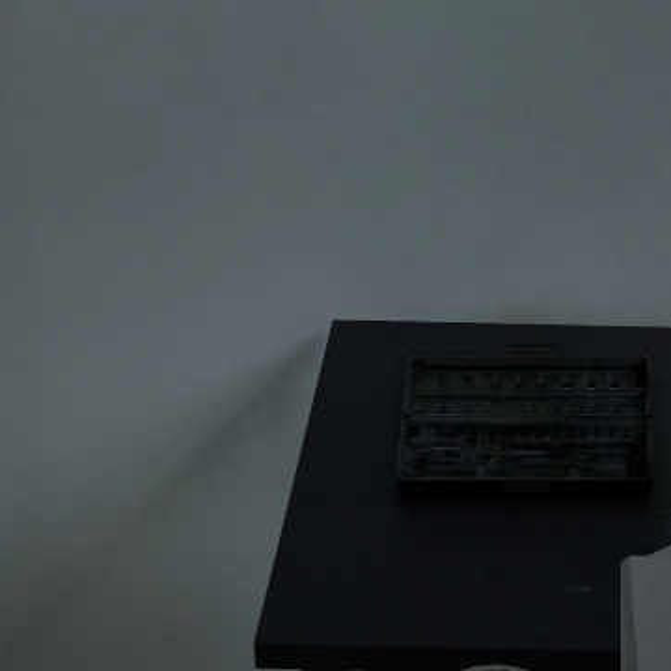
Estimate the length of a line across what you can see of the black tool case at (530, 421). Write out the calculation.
True span ≈ 22.4 cm
Edges: (403, 421), (650, 421)
Apparent span = 650 - 403 = 247 px
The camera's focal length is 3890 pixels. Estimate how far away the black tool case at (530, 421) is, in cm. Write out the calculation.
Depth = focal length × true span / apparent span = 3890 × 22.4 / 247 = 352.8 cm
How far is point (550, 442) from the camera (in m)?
3.495
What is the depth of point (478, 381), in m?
3.624
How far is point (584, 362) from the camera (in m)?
3.644
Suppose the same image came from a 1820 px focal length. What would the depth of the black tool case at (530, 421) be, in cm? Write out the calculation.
Depth = focal length × true span / apparent span = 1820 × 22.4 / 247 = 165.1 cm
